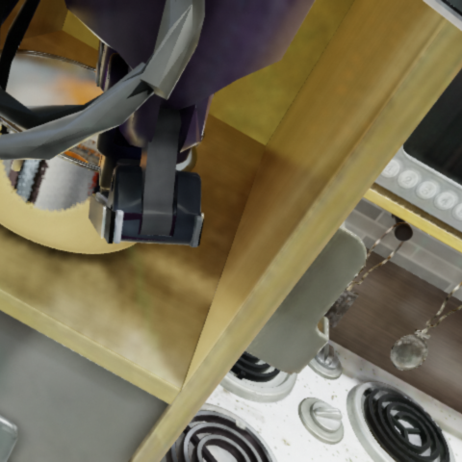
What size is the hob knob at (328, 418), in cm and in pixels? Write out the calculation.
Real size ≈ 3.6 cm
Edges: (309, 408), (341, 425)
Apparent size = √((341 − 309)² + (425 − 408)²) = 36 px
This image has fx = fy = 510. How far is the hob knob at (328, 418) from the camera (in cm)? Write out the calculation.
Depth = focal length × real size / apparent size = 510 × 3.6 / 36 = 51.0 cm
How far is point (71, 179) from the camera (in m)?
0.240
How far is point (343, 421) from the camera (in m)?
0.556
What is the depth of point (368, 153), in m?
0.170
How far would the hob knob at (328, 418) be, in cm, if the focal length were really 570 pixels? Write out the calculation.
Depth = focal length × real size / apparent size = 570 × 3.6 / 36 = 57.0 cm
